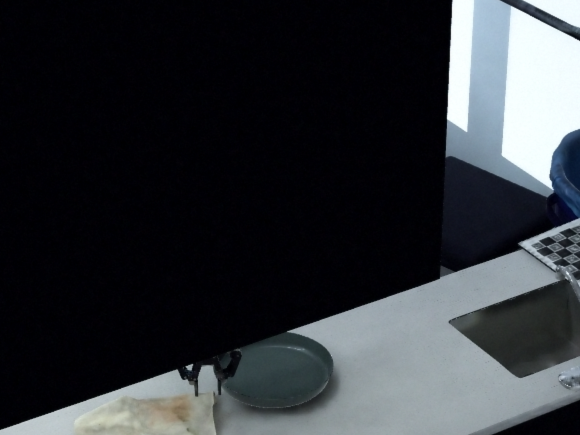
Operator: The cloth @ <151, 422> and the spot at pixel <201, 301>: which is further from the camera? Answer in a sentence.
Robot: Comparing the cloth @ <151, 422> with the spot at pixel <201, 301>, the object at greater depth is the cloth @ <151, 422>.
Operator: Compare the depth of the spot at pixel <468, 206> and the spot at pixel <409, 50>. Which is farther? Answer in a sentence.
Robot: Comparing the spot at pixel <409, 50> and the spot at pixel <468, 206>, the more distant object is the spot at pixel <468, 206>.
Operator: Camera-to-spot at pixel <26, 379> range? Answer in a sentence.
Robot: The range from the camera to the spot at pixel <26, 379> is 10.3 feet.
